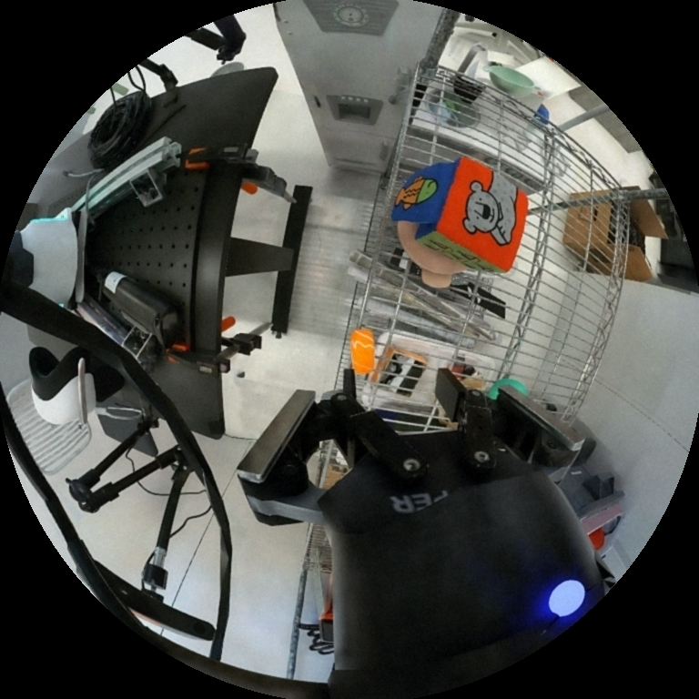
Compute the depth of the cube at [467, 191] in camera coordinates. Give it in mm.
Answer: 149 mm
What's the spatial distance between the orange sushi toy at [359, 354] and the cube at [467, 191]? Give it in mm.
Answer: 220 mm
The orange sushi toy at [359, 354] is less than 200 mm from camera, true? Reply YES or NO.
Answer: NO
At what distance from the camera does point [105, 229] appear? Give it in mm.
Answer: 228 mm
